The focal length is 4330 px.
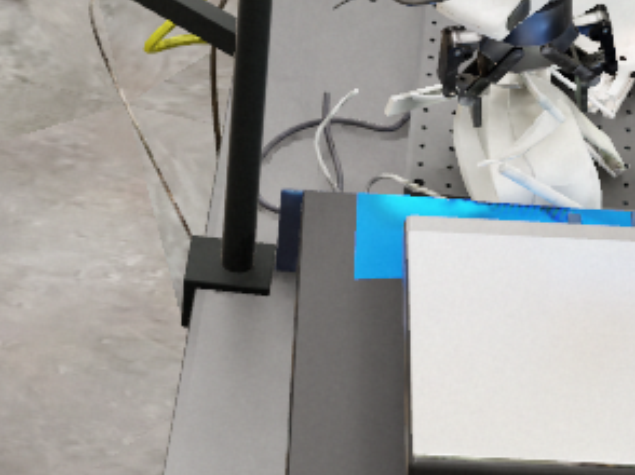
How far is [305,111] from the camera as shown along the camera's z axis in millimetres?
3788

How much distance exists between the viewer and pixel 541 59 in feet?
11.850

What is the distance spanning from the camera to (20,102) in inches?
196.50

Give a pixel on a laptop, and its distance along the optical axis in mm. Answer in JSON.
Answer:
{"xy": [541, 329], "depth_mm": 3388}

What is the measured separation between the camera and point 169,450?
3.442 meters

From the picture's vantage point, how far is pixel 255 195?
3.556m

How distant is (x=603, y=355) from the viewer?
3.369m

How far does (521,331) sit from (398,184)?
0.365 m

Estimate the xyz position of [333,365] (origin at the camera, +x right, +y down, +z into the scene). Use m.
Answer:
(0.013, 0.101, 3.396)

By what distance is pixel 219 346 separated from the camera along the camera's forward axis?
3.541 metres

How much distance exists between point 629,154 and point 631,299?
13.79 inches

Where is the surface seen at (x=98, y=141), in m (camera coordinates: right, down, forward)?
(-0.250, -0.109, 4.947)

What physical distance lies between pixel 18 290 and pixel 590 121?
3.678 feet

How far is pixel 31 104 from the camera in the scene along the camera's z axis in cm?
499.0
